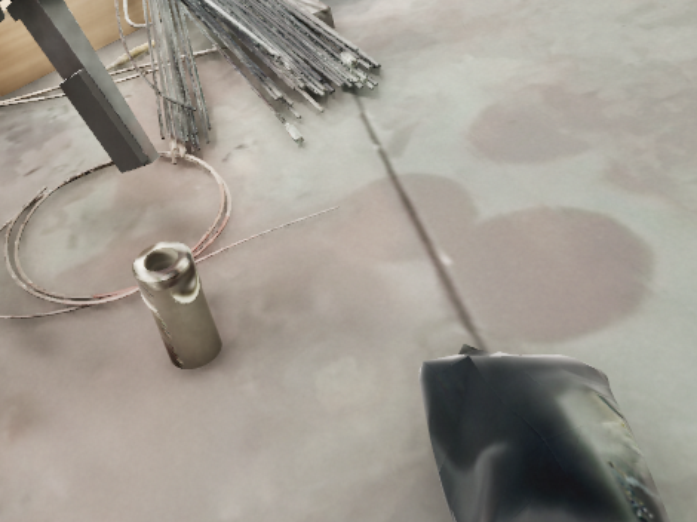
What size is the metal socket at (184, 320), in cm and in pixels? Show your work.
True span: about 4.9 cm
Endpoints: (154, 243), (203, 366)
Span in pixels = sqrt((203 - 154)^2 + (366 - 243)^2) = 132 px
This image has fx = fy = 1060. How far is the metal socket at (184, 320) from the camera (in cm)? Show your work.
Depth = focal length * true span / span in pixels = 1060 * 4.9 / 132 = 39.3 cm
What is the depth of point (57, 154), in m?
0.54
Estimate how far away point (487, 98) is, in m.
0.47
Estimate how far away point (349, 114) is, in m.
0.49
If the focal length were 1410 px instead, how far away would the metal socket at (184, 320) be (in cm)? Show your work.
Depth = focal length * true span / span in pixels = 1410 * 4.9 / 132 = 52.3 cm
